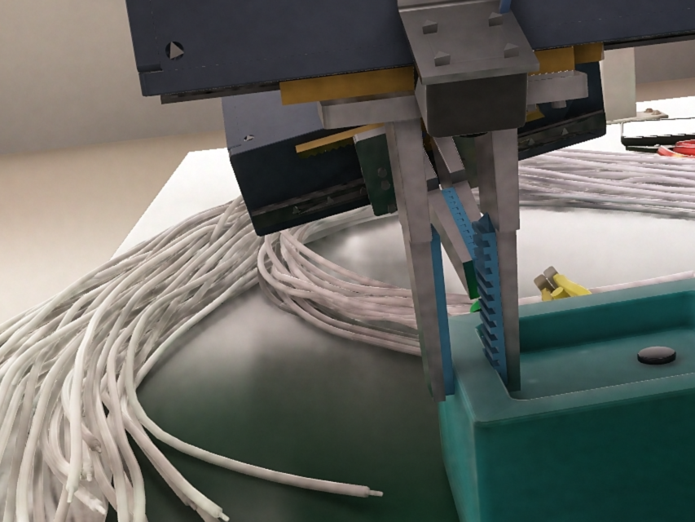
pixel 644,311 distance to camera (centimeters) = 34.5
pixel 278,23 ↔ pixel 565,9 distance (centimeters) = 7.3
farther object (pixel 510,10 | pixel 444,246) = pixel 444,246
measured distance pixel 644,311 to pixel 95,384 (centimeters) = 23.9
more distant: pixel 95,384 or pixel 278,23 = pixel 95,384
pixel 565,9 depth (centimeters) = 26.6
